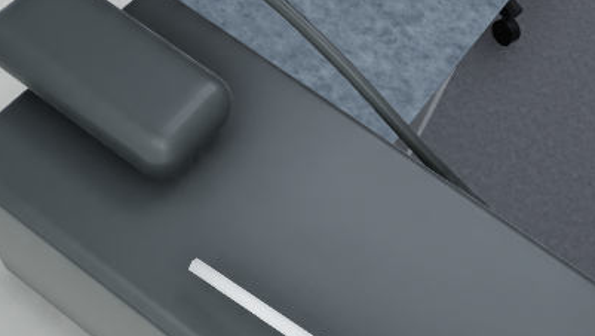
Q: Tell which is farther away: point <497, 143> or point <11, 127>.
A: point <497, 143>
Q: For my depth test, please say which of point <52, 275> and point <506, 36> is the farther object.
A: point <506, 36>
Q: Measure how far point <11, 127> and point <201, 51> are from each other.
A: 0.04 meters
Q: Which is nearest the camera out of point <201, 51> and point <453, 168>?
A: point <201, 51>
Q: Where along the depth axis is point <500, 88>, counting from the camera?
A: 1.54 meters
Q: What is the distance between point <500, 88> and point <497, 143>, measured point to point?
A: 0.13 meters
